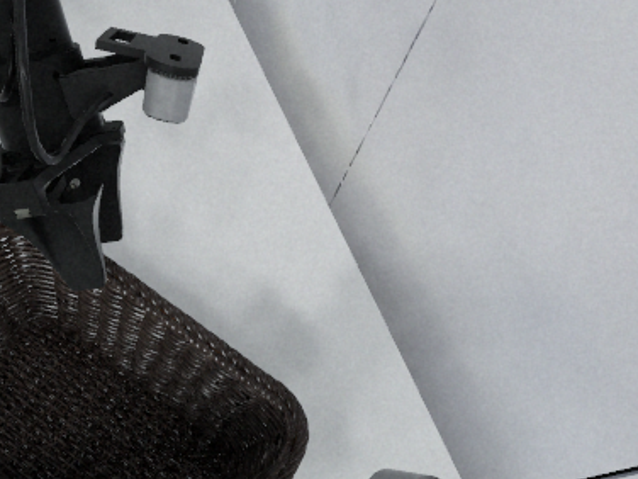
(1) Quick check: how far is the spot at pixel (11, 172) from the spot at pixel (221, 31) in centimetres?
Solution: I get 52.2 cm.
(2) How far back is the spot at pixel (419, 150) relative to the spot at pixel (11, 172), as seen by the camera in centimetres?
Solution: About 29.6 cm further away.
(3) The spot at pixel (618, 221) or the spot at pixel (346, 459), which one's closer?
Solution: The spot at pixel (618, 221) is nearer.
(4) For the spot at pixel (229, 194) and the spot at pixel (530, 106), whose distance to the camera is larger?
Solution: Farther: the spot at pixel (229, 194)
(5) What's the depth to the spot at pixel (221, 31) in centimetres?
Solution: The spot at pixel (221, 31) sits about 75.4 cm away.
